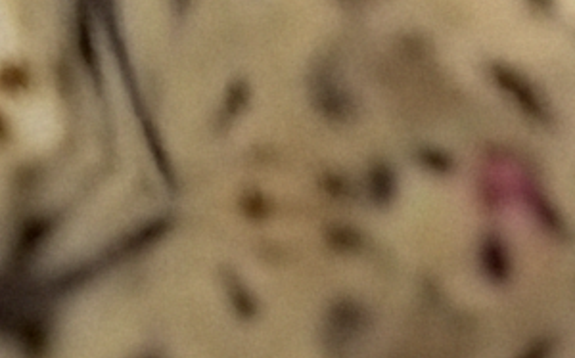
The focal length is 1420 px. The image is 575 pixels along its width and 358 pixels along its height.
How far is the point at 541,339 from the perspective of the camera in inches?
3.45

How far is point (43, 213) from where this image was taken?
8.8cm

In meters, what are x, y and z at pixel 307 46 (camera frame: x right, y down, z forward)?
(0.001, -0.008, 0.086)

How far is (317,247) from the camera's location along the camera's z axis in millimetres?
86

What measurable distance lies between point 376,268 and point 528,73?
0.049 feet

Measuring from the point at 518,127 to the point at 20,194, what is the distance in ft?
0.101

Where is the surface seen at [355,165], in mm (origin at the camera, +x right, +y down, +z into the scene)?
(4, -1, 86)

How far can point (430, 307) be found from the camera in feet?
0.281

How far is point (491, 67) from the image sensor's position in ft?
0.284

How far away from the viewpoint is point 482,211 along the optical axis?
86 millimetres

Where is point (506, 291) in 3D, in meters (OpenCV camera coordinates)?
(0.013, 0.007, 0.087)

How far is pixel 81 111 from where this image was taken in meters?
0.088

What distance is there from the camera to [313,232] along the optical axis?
0.086 meters

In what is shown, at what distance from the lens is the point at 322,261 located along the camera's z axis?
3.38 inches
